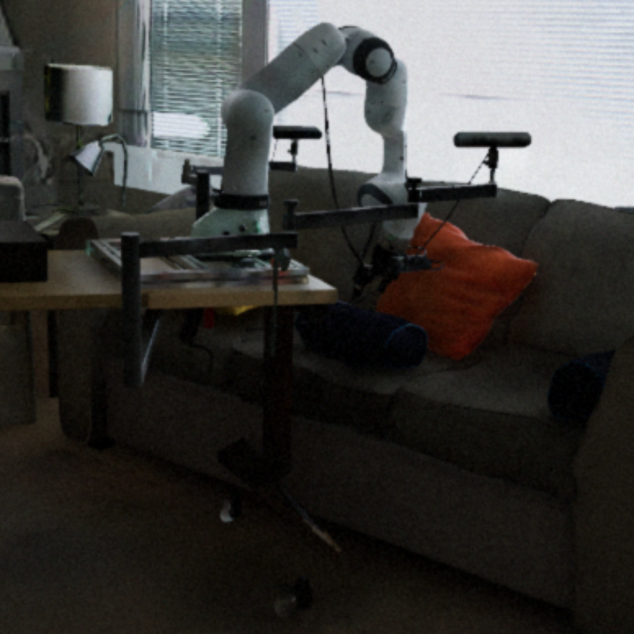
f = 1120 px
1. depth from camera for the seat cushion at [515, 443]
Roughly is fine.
2.7 m
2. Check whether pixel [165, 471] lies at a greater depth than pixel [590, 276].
yep
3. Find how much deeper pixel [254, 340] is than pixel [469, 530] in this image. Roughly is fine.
0.5 m
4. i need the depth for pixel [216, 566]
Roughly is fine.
3.0 m
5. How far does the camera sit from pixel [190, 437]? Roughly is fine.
3.5 m
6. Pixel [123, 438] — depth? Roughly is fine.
3.7 m
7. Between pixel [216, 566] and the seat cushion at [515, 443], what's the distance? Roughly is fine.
0.9 m
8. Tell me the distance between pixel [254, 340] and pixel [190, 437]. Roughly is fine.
0.4 m
